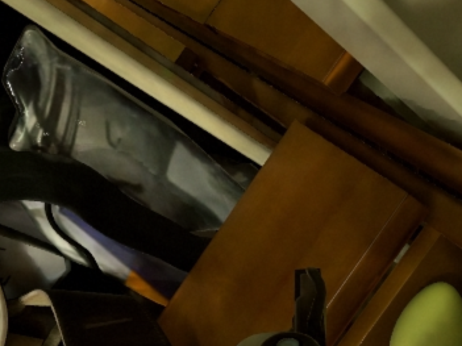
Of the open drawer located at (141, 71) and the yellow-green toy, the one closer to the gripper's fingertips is the yellow-green toy.
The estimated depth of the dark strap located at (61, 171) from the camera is 34.6 centimeters.
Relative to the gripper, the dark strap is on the left.
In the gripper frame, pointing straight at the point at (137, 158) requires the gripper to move down.
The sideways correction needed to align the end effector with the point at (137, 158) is 13.7 centimeters to the left.
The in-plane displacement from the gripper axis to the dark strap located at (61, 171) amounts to 16.4 centimeters to the left and 1.0 centimeters down.
